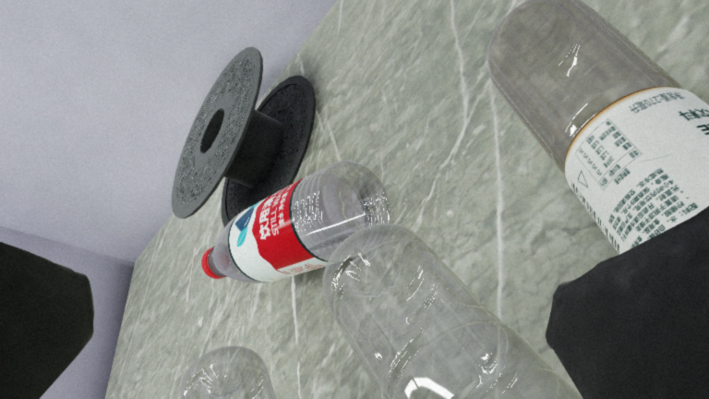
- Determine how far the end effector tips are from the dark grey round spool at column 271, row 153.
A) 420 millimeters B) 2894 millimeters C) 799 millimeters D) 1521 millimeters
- A
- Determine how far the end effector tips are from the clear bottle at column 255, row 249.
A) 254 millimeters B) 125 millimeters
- A
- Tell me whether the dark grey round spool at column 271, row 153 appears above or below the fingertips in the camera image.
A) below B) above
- B
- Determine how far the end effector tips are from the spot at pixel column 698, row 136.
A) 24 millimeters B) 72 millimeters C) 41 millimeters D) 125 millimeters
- D
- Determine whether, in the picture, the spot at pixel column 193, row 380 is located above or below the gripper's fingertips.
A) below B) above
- A
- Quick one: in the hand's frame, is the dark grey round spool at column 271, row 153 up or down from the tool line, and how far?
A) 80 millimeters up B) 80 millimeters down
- B
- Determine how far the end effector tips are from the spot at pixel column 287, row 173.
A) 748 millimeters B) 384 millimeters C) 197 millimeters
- B
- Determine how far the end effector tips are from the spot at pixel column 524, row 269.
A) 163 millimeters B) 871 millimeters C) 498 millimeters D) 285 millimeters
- A
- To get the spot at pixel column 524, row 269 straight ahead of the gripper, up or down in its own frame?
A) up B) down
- B
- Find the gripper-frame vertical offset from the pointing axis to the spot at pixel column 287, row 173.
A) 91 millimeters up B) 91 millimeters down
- B
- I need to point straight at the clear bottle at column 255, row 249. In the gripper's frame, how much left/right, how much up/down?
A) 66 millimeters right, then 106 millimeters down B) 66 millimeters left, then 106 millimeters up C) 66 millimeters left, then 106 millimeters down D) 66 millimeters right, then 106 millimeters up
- C
